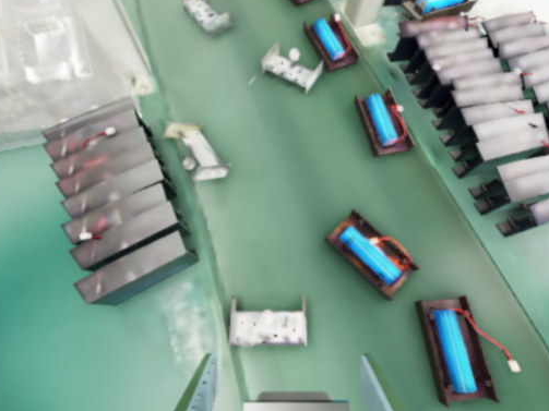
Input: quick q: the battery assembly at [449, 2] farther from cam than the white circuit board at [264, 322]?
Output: Yep
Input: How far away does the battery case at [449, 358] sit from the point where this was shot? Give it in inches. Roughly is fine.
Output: 10 in
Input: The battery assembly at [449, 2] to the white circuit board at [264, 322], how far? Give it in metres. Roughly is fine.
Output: 0.45 m
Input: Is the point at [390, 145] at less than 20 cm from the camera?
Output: Nope
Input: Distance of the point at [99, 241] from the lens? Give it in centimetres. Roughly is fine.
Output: 24 cm
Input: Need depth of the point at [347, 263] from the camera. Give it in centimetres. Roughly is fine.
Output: 29 cm
